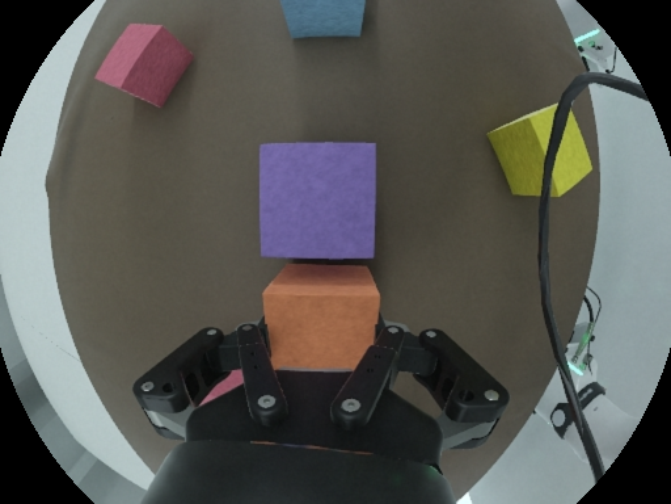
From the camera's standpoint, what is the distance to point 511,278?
0.194 m

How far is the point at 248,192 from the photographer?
0.594ft

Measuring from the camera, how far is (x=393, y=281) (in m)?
0.195

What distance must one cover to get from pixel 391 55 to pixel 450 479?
64.3cm

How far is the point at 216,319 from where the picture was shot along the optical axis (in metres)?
0.203

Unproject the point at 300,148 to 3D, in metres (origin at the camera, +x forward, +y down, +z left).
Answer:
(0.116, -0.053, 0.018)

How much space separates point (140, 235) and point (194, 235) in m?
0.073

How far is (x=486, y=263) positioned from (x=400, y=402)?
17.6cm

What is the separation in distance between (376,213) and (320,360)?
0.378ft

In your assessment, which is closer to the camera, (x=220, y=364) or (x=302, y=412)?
(x=302, y=412)

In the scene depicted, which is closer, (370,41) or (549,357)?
(370,41)

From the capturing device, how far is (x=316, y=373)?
0.277 feet

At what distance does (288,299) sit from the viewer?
4.76 inches

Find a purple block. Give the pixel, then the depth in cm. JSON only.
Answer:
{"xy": [330, 194], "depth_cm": 12.1}

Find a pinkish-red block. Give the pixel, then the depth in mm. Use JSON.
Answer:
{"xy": [142, 75], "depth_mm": 114}

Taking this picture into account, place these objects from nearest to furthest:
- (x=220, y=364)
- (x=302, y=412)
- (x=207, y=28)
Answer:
(x=302, y=412) → (x=220, y=364) → (x=207, y=28)

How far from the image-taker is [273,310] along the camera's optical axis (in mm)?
122

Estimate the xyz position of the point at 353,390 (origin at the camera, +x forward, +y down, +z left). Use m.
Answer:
(0.067, 0.044, -0.006)

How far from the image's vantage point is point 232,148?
17.4cm
